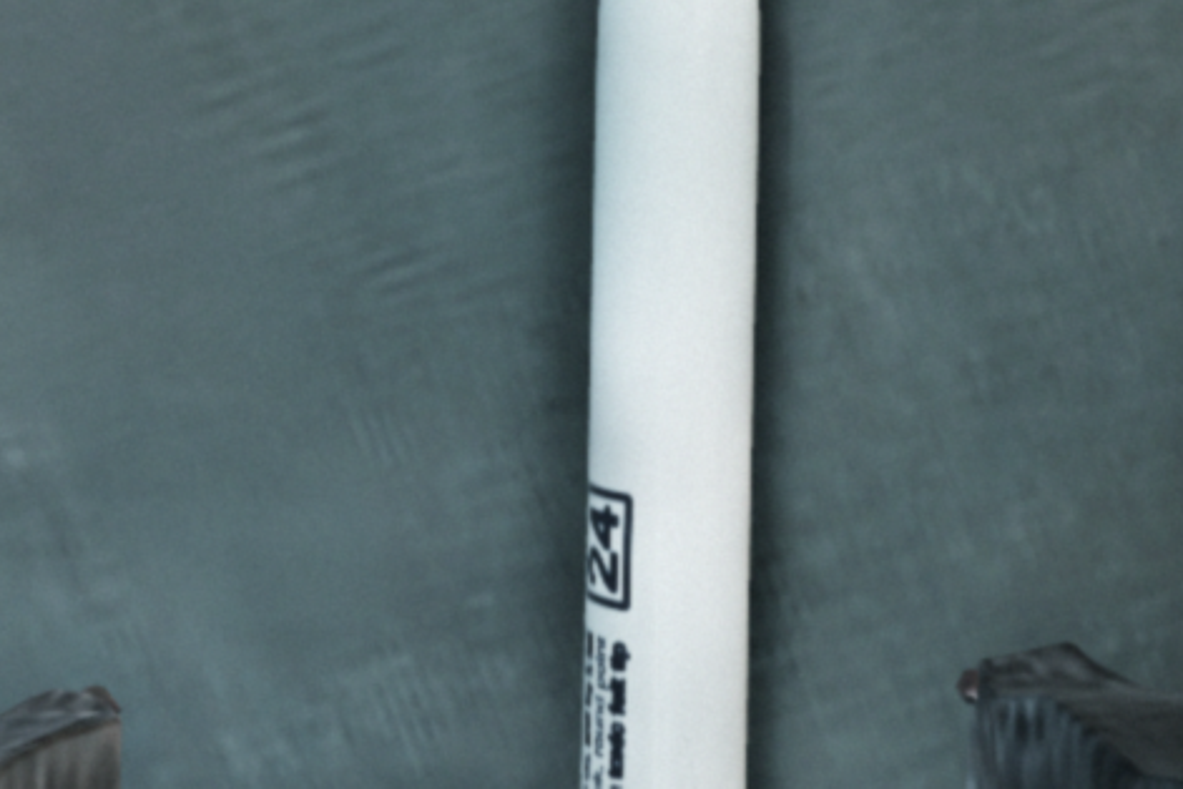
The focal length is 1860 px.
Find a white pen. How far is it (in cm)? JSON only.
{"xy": [644, 599], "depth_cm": 12.7}
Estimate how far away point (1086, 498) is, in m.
0.138
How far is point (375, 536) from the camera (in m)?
0.138
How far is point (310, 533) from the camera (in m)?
0.138
